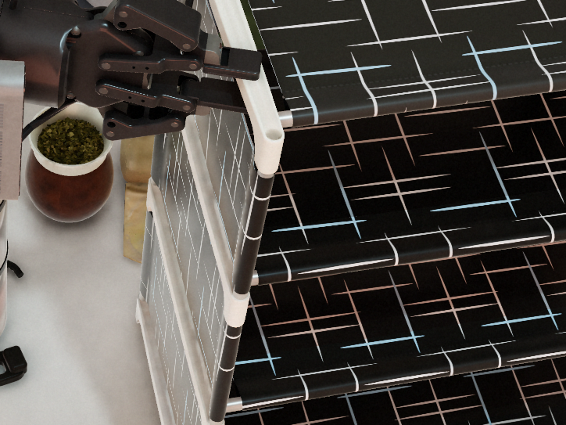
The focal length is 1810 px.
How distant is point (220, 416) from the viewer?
1.449 m

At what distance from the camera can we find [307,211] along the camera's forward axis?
1393 millimetres

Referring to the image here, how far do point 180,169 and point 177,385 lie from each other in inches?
9.06

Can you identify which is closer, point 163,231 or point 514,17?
point 514,17

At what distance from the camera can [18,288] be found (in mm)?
1787

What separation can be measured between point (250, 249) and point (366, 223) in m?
0.149

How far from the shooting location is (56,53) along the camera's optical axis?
1.181 meters

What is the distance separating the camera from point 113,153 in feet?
6.256

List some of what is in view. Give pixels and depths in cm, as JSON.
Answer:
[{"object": "black clip", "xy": [18, 366], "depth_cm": 171.0}]

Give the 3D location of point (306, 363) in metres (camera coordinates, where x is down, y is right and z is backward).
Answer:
(0.127, 0.019, -1.523)

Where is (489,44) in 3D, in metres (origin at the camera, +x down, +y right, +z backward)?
(-0.118, 0.145, -1.269)

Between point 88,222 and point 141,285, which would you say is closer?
point 141,285

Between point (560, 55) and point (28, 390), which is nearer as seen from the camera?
point (560, 55)

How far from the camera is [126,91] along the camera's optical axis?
121.9 centimetres

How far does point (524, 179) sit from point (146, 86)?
362 millimetres

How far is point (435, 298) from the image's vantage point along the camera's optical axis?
158.1 cm

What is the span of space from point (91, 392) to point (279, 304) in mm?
262

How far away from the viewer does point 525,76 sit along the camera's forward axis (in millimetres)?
1247
